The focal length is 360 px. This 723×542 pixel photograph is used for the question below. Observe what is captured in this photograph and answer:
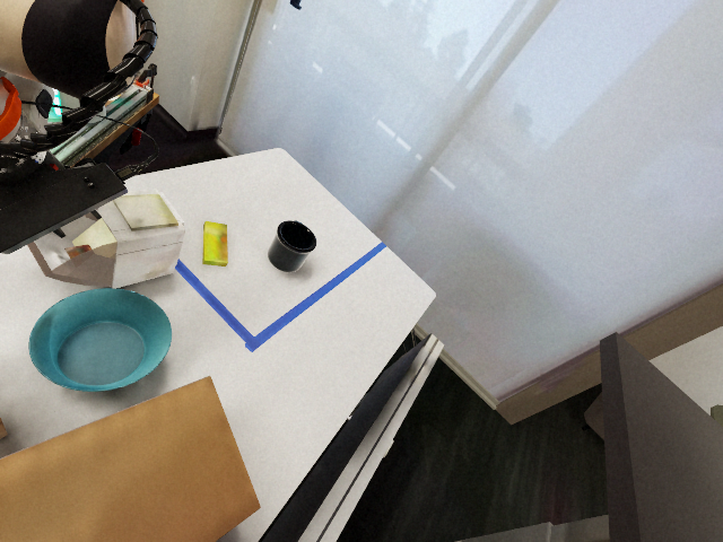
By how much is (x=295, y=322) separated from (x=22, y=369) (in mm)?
467

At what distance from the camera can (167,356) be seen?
0.652m

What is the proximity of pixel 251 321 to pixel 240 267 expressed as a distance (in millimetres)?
150

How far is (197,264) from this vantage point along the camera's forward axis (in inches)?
31.63

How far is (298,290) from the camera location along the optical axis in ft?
2.978

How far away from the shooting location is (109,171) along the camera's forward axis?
15.96 inches

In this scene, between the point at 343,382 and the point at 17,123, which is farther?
the point at 343,382

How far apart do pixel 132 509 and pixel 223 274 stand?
0.498 meters

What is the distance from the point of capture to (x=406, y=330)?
101.9cm

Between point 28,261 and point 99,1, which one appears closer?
point 99,1

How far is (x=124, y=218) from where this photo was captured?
0.613m

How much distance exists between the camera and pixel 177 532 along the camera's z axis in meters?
0.413

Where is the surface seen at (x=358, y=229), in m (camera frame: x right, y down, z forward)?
(-0.010, -0.139, 1.210)

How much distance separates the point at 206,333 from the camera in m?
0.715

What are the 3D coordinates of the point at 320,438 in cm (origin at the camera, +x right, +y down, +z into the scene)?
(-8.0, 32.7, 70.0)

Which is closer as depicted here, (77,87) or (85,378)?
(77,87)

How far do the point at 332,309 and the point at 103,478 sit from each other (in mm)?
582
